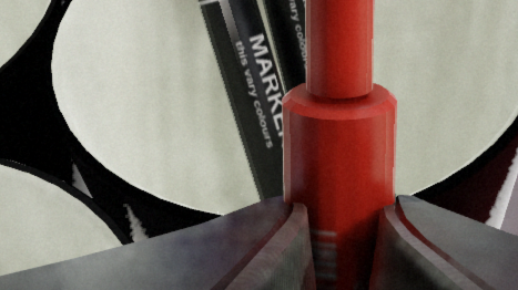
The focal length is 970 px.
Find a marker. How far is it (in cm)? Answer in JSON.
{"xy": [257, 66], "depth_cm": 20.1}
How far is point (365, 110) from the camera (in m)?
0.083
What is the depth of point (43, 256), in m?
0.172
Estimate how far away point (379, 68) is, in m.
0.238
